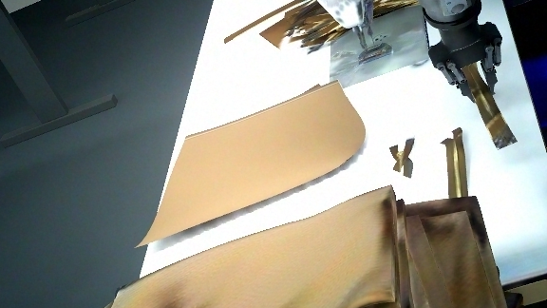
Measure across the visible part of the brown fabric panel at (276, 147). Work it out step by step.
Physical size ≈ 32.8 cm
Edges: (165, 191), (358, 115)
Size in the image = sqrt((358 - 165)^2 + (191 - 115)^2) = 207 px
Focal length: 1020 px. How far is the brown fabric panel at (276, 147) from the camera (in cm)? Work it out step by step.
Depth = focal length * physical size / size in the image = 1020 * 32.8 / 207 = 161.6 cm
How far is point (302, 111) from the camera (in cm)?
166.4
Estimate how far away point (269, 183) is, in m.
1.498
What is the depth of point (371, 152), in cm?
149.5
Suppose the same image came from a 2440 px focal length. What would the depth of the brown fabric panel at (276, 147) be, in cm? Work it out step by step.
Depth = focal length * physical size / size in the image = 2440 * 32.8 / 207 = 386.6 cm
